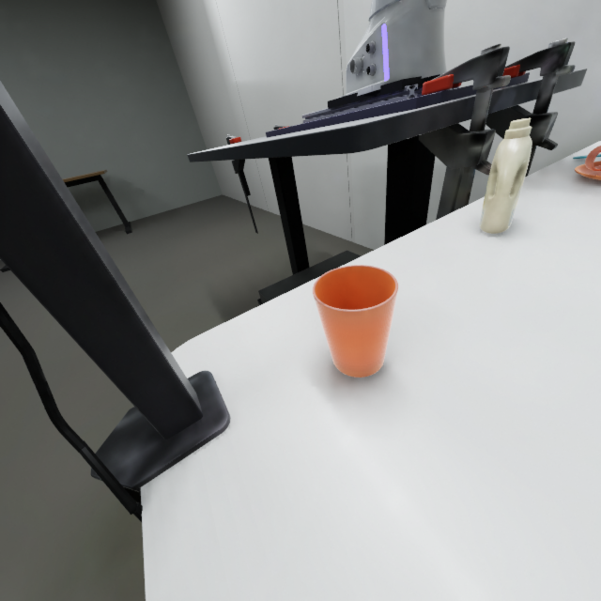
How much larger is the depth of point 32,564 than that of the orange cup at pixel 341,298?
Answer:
roughly 18.7 in
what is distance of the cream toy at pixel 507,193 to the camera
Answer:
roughly 8.8 in
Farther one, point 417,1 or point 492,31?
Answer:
point 492,31
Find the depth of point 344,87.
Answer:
roughly 52.8 in
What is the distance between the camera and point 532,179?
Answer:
roughly 14.2 in
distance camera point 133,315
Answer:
roughly 3.7 in
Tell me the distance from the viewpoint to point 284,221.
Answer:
roughly 43.3 in
